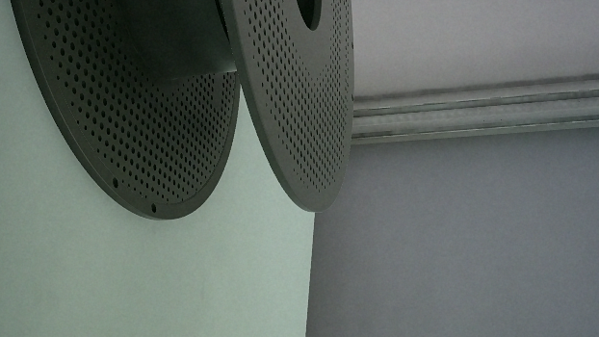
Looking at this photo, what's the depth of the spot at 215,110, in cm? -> around 35.4 cm
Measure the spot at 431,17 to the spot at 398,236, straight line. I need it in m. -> around 0.186 m
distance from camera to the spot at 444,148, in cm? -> around 65.2 cm
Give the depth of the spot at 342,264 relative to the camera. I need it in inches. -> around 24.2 in
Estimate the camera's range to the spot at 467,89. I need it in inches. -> around 25.2 in
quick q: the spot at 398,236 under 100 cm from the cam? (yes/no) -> yes
